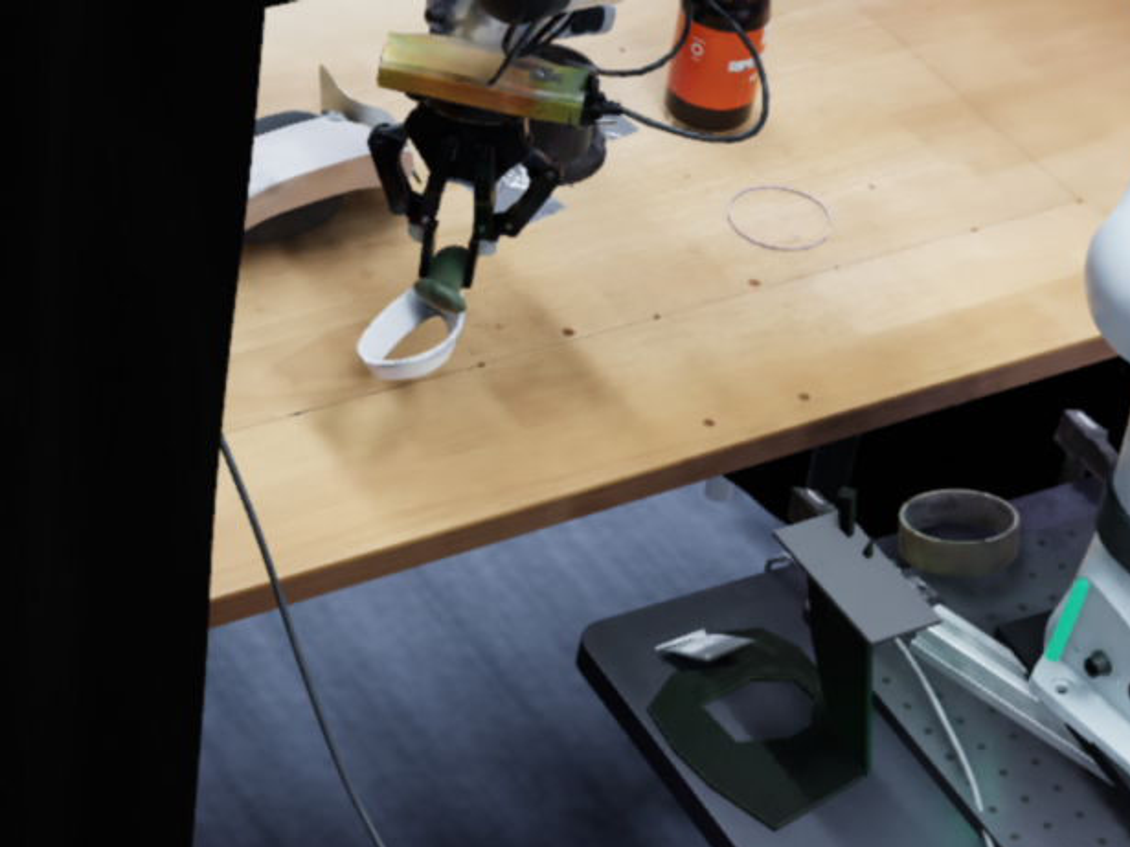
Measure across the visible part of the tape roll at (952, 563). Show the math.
Real size ≈ 8.0 cm
Opposite edges: (898, 532), (1017, 532)
Size in the image = 1017 - 898 = 119 px
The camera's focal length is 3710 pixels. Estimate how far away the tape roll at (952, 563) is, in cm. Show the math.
Distance from the camera = focal length × real size / size in the image = 3710 × 8.0 / 119 = 249.4 cm
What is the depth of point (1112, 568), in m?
2.340
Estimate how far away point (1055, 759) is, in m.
2.386
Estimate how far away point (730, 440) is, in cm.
257.9
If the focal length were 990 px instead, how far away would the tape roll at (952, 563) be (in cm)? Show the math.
Distance from the camera = focal length × real size / size in the image = 990 × 8.0 / 119 = 66.6 cm
